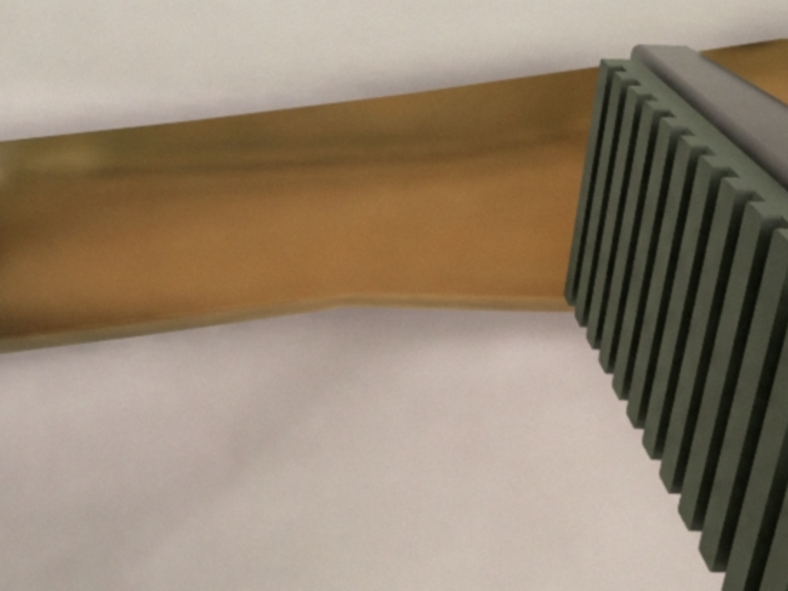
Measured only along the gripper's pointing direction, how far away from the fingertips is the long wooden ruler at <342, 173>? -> Looks like 0.5 centimeters.
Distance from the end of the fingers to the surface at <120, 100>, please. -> Something like 2.7 centimeters.
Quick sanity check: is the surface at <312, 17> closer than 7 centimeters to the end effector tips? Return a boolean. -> true
